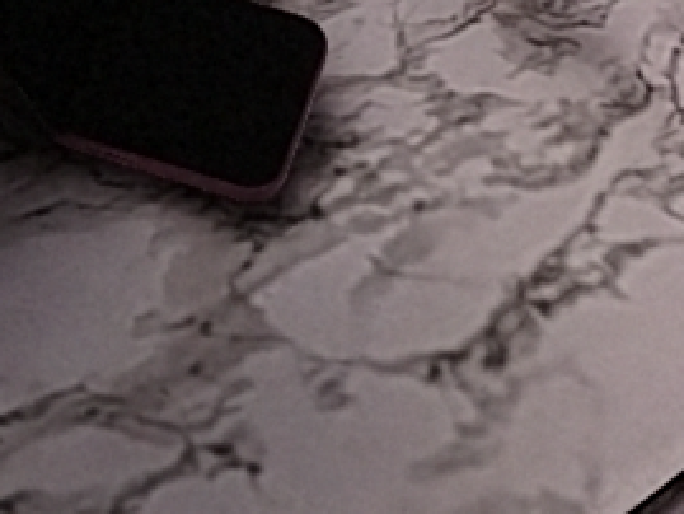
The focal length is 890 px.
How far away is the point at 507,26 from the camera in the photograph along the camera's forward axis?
1.188ft

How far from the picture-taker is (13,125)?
0.27m

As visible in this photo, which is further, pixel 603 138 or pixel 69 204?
pixel 603 138

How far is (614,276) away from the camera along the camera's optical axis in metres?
0.31

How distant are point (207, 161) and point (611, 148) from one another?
15.0 centimetres

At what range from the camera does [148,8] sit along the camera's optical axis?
1.010 feet

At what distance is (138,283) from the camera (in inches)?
10.72

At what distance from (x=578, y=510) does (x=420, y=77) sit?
165 mm

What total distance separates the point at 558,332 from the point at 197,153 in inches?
5.12

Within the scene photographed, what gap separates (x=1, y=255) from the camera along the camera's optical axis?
0.27 metres

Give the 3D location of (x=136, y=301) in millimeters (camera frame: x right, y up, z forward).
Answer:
(-64, -14, 269)

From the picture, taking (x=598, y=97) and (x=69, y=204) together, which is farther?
(x=598, y=97)

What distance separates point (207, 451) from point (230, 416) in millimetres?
13

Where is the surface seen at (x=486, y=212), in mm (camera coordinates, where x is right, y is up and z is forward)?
(49, 14, 313)

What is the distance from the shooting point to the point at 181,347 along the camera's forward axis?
0.866 ft

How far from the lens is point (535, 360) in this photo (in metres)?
0.29
